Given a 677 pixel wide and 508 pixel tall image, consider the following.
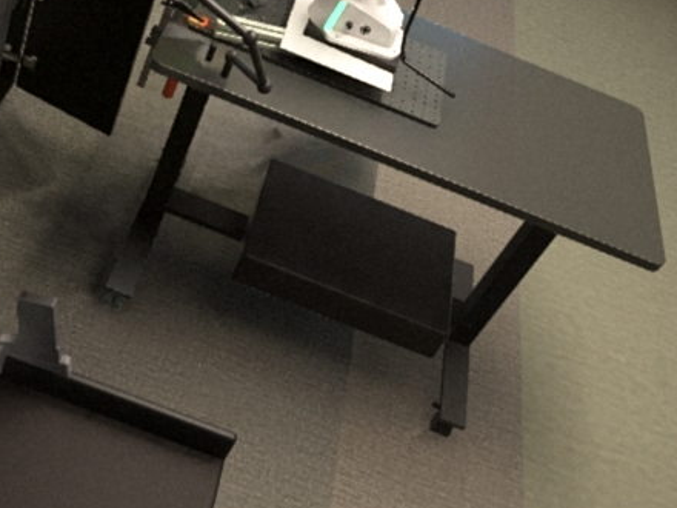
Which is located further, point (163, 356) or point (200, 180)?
point (200, 180)

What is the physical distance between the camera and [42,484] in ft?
5.162

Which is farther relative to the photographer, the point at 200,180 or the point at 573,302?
the point at 573,302

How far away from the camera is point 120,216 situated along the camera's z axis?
280.9 cm

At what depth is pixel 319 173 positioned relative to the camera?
328.1 centimetres

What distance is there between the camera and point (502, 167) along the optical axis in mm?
2283

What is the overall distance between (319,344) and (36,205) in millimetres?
847

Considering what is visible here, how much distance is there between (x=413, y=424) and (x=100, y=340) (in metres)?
0.836

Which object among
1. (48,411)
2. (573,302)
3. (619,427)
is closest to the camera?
(48,411)

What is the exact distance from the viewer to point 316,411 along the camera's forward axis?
2.624 m

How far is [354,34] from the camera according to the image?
2244 mm

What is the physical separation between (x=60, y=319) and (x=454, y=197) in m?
1.482

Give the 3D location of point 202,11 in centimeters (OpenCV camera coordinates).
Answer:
(-29.6, -52.8, 223.2)

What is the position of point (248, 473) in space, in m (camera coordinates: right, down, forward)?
(-0.211, 0.512, 2.416)

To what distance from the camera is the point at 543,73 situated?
2.638 m

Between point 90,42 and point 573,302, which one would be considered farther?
point 573,302

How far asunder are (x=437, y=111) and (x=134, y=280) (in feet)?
2.799

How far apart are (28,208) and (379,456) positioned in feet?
3.669

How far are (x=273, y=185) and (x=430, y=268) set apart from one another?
461 millimetres

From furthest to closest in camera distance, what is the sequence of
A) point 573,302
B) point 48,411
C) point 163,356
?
point 573,302 → point 163,356 → point 48,411

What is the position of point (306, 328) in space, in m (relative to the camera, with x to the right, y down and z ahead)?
(-0.087, 0.201, 2.805)

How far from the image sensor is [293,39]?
2214mm

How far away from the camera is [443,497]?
2.606m
